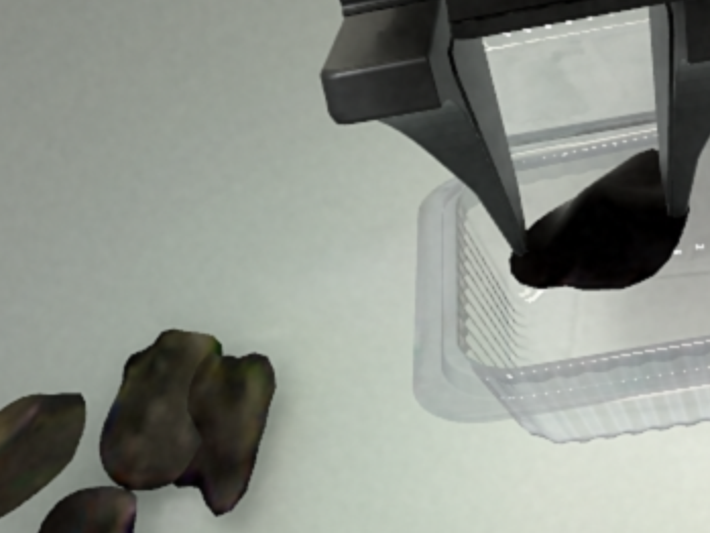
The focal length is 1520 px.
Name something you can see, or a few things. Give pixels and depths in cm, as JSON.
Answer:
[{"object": "loose mushroom", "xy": [621, 216], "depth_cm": 37.1}]

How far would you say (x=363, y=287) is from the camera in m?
0.50

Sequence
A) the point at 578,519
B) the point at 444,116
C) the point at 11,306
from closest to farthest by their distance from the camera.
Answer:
the point at 444,116 < the point at 578,519 < the point at 11,306

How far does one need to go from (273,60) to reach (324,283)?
0.16m

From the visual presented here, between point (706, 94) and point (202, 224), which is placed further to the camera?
point (202, 224)

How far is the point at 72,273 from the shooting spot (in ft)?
1.81

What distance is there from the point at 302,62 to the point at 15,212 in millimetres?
134

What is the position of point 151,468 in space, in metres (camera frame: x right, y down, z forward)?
(-0.061, 0.060, 0.449)

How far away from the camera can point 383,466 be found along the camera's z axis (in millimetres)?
436

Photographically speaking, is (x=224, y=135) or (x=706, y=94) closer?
(x=706, y=94)

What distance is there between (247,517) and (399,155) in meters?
0.17

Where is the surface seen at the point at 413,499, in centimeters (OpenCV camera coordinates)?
(1.6, 6.5, 42.3)

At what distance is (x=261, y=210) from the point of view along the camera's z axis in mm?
554

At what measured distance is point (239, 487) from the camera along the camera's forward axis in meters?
0.43

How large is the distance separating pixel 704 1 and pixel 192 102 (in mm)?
386

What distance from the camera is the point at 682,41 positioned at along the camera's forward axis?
277 millimetres

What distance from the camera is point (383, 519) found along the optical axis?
42.0cm

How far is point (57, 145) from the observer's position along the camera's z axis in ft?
2.06
